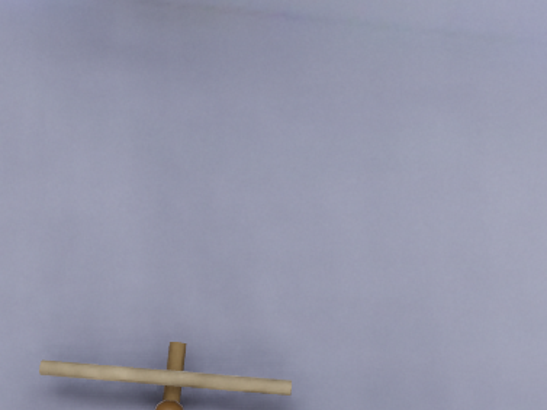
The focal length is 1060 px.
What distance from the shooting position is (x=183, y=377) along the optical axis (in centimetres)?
17.5

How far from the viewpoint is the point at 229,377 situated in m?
0.175

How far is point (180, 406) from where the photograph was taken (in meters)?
0.176

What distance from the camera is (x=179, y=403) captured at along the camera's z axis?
17.7 centimetres

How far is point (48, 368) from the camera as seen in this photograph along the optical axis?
0.579 feet

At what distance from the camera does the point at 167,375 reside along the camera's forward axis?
0.175 meters

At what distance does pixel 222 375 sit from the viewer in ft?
0.575

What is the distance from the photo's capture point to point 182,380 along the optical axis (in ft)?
0.574

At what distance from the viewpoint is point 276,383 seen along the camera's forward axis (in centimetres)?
17.4
